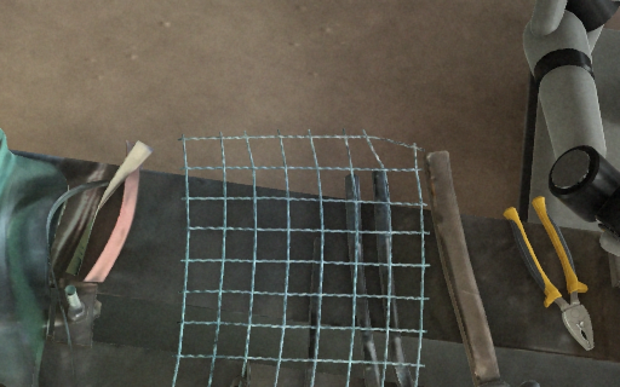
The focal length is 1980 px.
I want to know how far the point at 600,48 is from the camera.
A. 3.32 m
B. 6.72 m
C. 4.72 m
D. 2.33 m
A
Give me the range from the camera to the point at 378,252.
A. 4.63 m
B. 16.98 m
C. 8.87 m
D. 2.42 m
D
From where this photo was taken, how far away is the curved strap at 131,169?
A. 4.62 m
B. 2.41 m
B
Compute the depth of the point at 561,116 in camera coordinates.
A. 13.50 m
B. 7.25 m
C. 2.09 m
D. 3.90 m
C
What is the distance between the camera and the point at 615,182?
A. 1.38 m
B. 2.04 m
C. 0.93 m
B
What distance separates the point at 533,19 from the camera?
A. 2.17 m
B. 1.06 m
A
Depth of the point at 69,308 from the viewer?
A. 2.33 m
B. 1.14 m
A
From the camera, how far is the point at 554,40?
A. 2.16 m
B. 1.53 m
A
